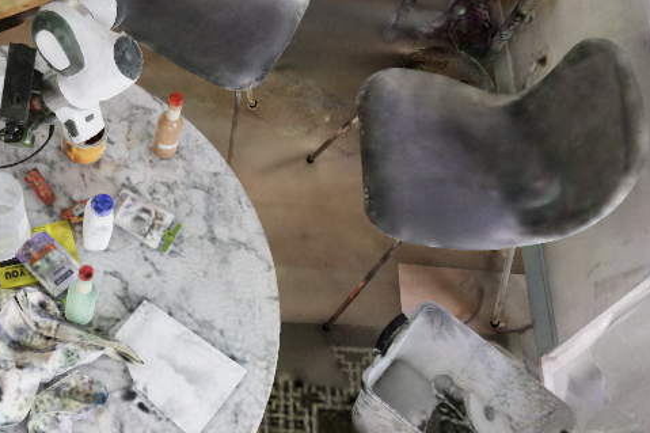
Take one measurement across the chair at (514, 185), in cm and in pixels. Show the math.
Actual span ≈ 59.9 cm
Edge pixels: (363, 209), (643, 166)
Span in the image = √((643 - 363)² + (209 - 166)²) = 283 px
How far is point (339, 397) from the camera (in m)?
2.622
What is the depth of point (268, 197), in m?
2.890
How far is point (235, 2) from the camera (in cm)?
264.1
